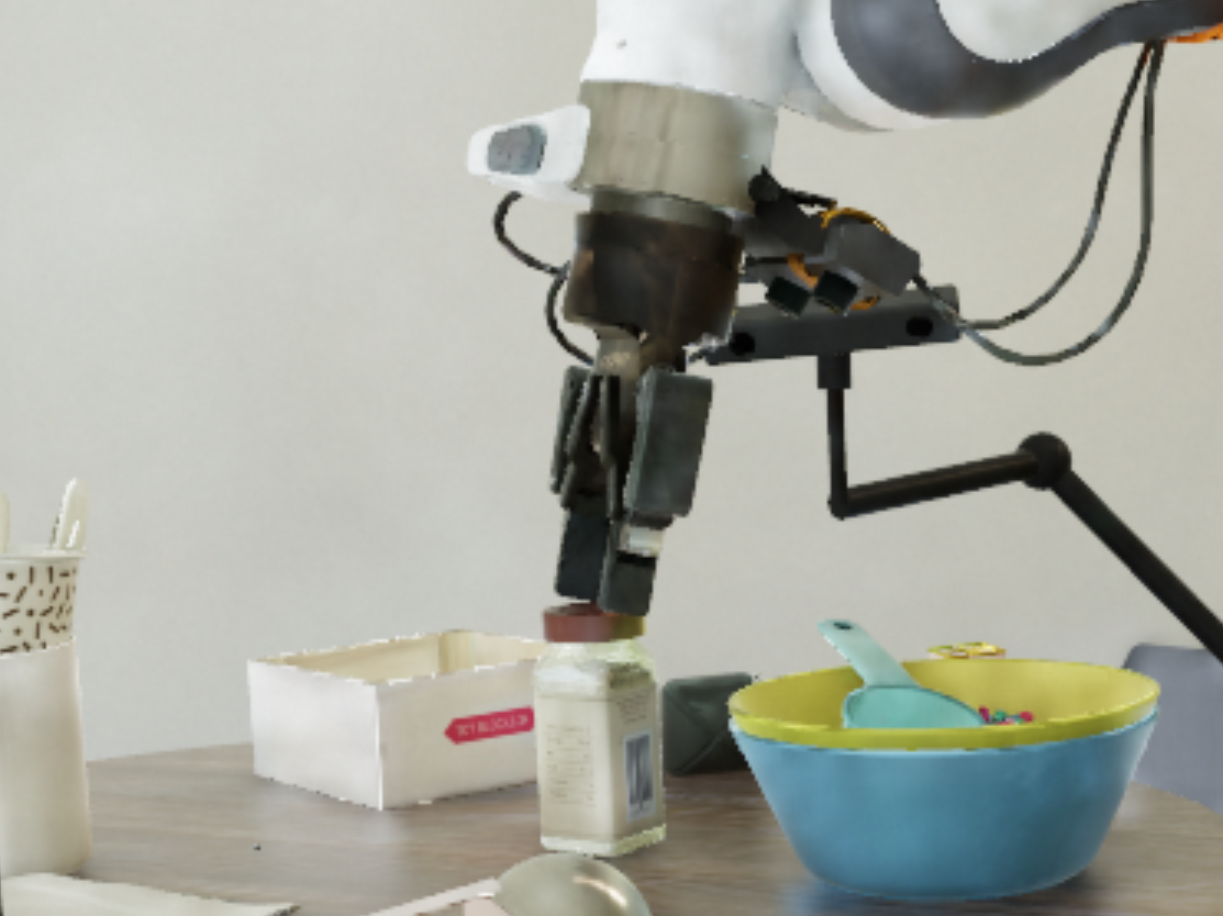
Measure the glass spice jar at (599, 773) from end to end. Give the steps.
True span ≈ 9.3 cm
Endpoints: (593, 643), (604, 856)
Span in the image = √((604 − 593)² + (856 − 643)²) = 213 px
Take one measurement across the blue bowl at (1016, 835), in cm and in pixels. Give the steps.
True span ≈ 13.7 cm
Endpoints: (774, 811), (1120, 800)
Span in the image = √((1120 − 774)² + (811 − 800)²) = 346 px
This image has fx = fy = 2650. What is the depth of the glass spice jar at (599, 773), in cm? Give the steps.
Depth = focal length × true span ÷ span in the image = 2650 × 9.3 ÷ 213 = 115.7 cm
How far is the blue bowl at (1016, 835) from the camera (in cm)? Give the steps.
Depth = focal length × true span ÷ span in the image = 2650 × 13.7 ÷ 346 = 104.9 cm
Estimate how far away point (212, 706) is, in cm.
257.4
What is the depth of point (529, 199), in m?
2.633
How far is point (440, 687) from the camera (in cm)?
128.9
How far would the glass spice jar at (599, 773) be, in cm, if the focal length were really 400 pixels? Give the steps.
Depth = focal length × true span ÷ span in the image = 400 × 9.3 ÷ 213 = 17.5 cm
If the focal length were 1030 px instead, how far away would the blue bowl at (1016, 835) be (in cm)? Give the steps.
Depth = focal length × true span ÷ span in the image = 1030 × 13.7 ÷ 346 = 40.8 cm
